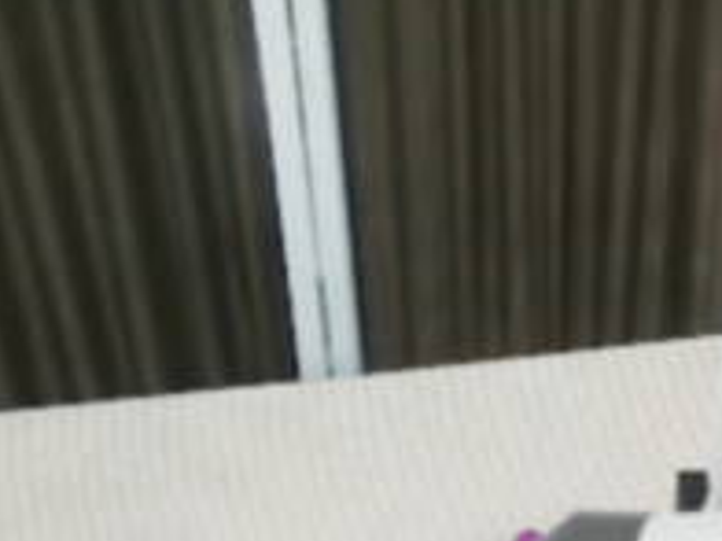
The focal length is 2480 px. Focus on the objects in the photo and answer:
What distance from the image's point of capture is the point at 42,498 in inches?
65.85

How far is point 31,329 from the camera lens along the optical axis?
1.950m

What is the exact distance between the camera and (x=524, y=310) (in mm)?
2083

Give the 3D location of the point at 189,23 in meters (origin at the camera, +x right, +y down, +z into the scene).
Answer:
(-0.121, -0.176, 1.794)

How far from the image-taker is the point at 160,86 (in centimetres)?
182.5

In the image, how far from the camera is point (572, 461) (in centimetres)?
166.1

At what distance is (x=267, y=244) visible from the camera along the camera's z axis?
1974 mm

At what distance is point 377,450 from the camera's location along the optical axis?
1680 millimetres

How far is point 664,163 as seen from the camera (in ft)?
6.479

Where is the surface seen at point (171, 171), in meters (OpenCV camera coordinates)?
(-0.141, -0.075, 1.886)

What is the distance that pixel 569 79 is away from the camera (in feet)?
6.226
